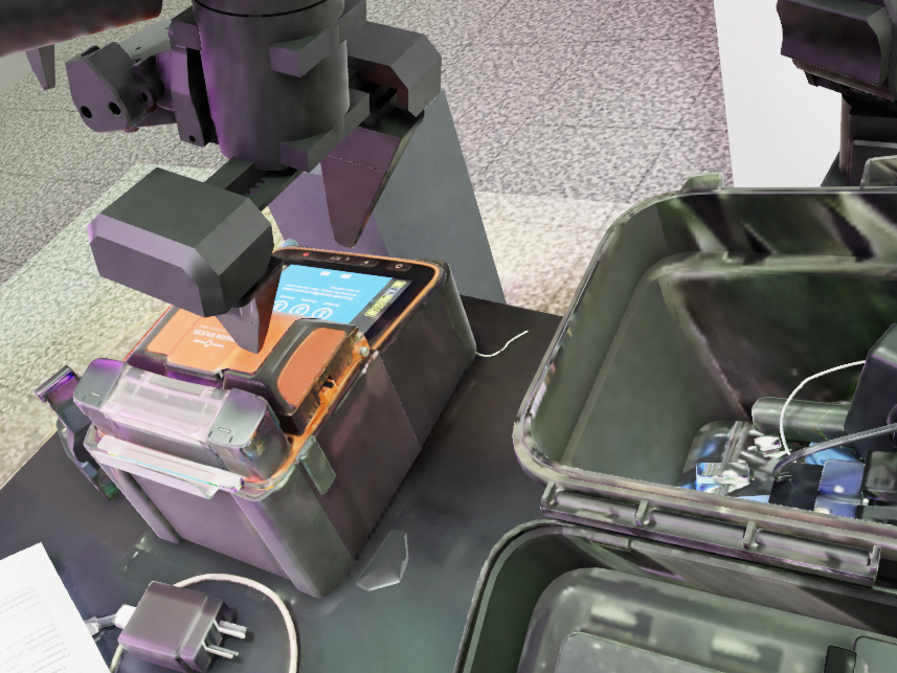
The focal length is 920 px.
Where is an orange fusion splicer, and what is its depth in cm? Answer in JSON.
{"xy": [393, 361], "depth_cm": 50.8}
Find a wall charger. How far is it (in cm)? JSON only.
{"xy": [175, 635], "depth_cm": 48.9}
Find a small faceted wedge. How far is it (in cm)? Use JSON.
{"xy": [387, 563], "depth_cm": 49.9}
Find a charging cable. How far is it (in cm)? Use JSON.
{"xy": [187, 581], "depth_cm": 53.4}
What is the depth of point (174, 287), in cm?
33.1
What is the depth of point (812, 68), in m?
0.526
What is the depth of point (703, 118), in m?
2.081
